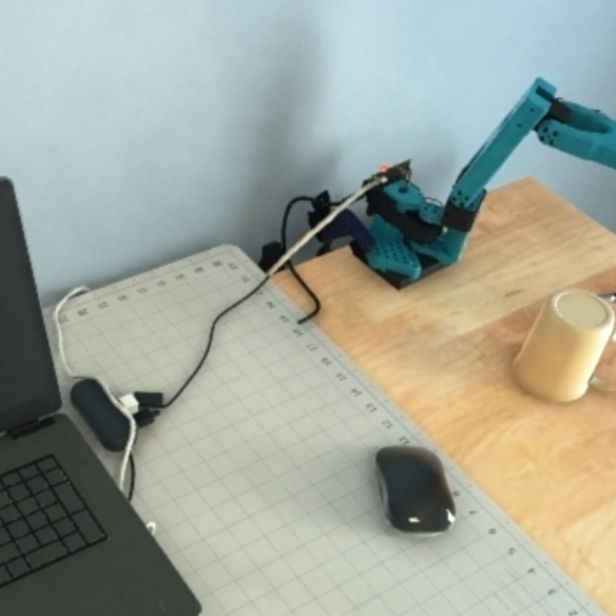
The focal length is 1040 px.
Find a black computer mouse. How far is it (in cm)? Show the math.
Pixel: (409, 470)
Endpoints: (378, 498), (448, 482)
Size in the image = √((448 − 378)² + (498 − 482)²) = 72 px
Physical size ≈ 6.5 cm
Distance = focal length × physical size / size in the image = 1040 × 6.5 / 72 = 93.9 cm
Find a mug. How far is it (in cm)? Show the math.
Pixel: (569, 318)
Endpoints: (555, 401), (606, 302)
Size in the image = √((606 − 555)² + (401 − 302)²) = 111 px
Physical size ≈ 11.4 cm
Distance = focal length × physical size / size in the image = 1040 × 11.4 / 111 = 106.8 cm
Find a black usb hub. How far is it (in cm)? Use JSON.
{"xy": [109, 435], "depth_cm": 99.5}
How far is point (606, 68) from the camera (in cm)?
149.8
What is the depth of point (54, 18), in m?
0.932
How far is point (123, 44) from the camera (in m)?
0.991
